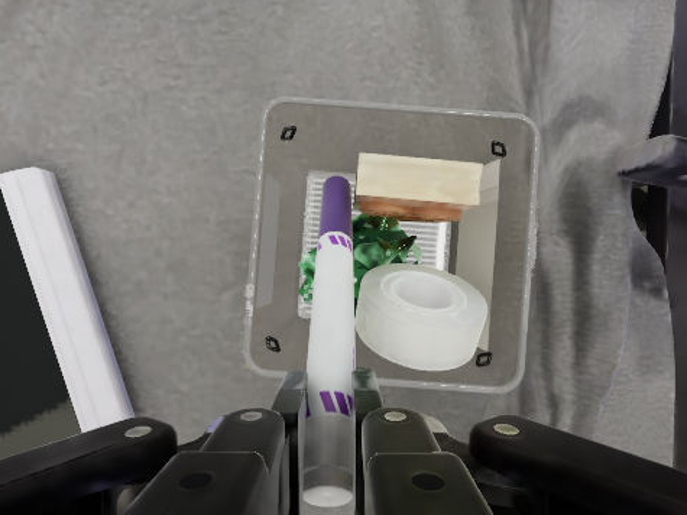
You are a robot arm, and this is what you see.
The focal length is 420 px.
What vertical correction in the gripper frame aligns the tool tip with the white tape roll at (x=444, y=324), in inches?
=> 0.7 in up.
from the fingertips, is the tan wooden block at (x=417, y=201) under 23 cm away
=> Yes.
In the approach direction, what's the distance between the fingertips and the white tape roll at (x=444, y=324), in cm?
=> 3.2 cm.
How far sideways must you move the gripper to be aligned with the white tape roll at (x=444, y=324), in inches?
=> 1.6 in to the right.
